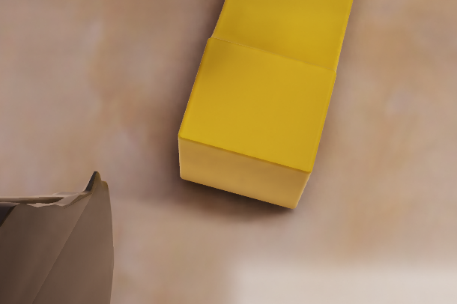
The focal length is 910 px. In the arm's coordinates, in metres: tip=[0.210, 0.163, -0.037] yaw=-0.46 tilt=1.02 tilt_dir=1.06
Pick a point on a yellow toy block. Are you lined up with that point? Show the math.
Yellow toy block: at (261, 86)
Where the gripper would land if it went straight down: (263, 257)
Error right in the picture ≈ -0.003 m
Error up in the picture ≈ 0.024 m
Picture right, in the arm's axes = (cos(yaw), sin(yaw)) = (cos(-0.46), sin(-0.46)) = (0.896, -0.444)
Picture up, in the arm's axes = (-sin(yaw), cos(yaw)) = (0.444, 0.896)
Move = error right × picture right + error up × picture up = -0.003 × (0.896, -0.444) + 0.024 × (0.444, 0.896) = (0.008, 0.023) m
New position = tip + move = (0.210, 0.163) + (0.008, 0.023) = (0.218, 0.186) m
Length of the move = √(0.008² + 0.023²) = 0.024 m
Lined up (within 0.02 m)? 0.024 ≥ 0.02, so no
